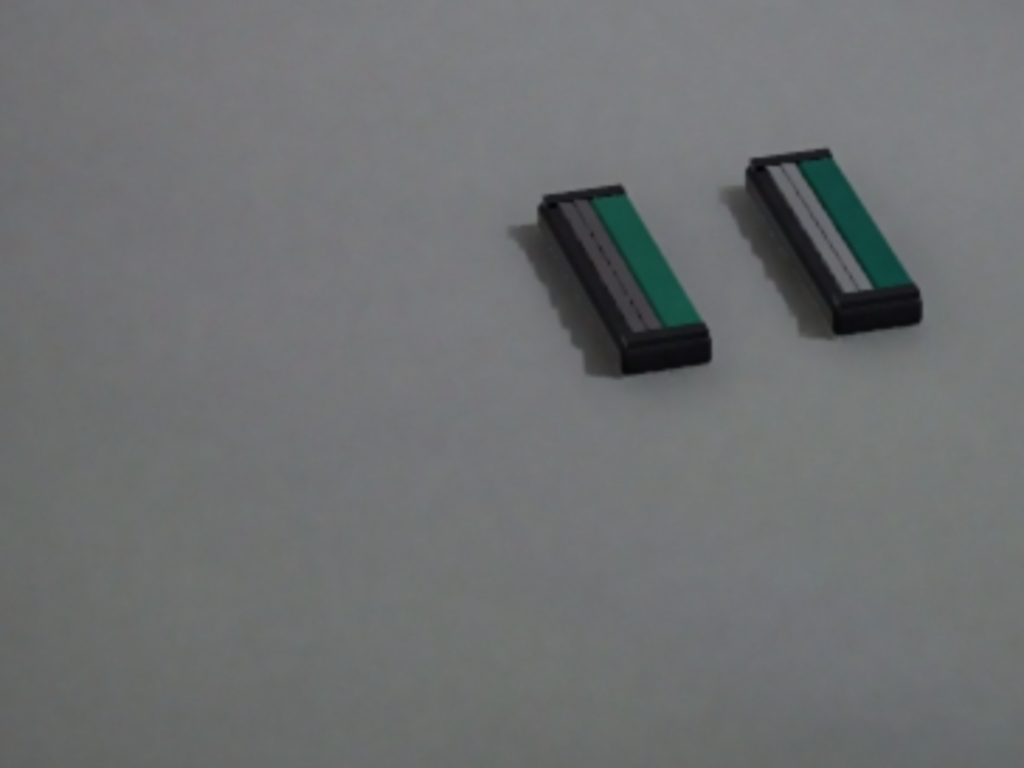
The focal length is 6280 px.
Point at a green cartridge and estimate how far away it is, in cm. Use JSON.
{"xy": [642, 279], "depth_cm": 73.4}
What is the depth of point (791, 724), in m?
0.66
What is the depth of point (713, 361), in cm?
72.7
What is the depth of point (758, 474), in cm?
70.5
